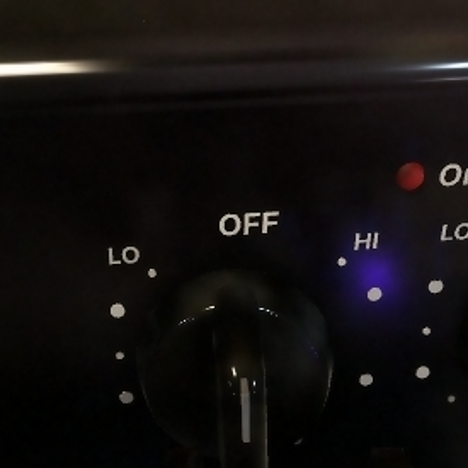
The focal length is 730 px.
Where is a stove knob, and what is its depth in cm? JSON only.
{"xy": [247, 380], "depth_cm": 13.8}
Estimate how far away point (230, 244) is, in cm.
15.8
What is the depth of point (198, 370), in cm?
15.8
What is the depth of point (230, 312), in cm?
14.9
